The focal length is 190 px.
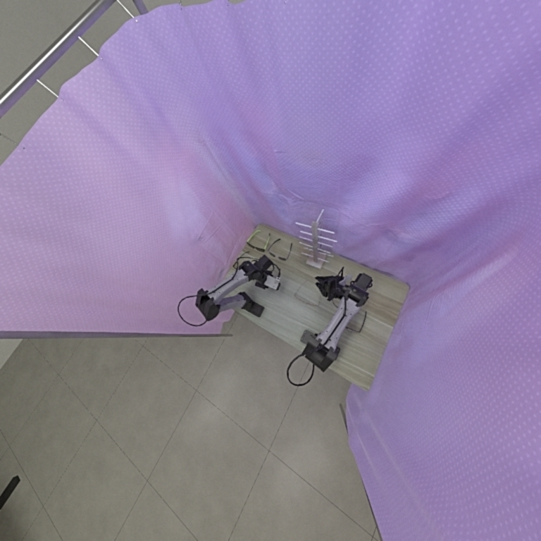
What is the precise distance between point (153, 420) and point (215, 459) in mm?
695

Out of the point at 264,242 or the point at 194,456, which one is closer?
the point at 264,242

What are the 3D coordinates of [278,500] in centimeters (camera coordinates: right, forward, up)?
(6.0, 143.1, -171.0)

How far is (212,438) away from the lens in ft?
5.437

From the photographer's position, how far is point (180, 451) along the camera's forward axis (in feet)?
5.514

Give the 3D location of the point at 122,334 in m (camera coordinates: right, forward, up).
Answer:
(-0.626, 0.812, -0.269)

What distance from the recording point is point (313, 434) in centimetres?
150.5

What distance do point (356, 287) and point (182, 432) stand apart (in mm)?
2060

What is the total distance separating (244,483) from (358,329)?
160.0 centimetres

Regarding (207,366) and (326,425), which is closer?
(326,425)

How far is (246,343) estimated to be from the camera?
1.841 meters

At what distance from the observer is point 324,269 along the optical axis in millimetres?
1142

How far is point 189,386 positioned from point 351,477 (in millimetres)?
1484

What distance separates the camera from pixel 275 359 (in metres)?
1.738

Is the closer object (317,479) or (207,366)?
(317,479)

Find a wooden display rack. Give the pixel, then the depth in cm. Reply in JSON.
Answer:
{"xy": [317, 259], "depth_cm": 111.3}

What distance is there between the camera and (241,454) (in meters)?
1.572

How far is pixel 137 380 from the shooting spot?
1978 mm
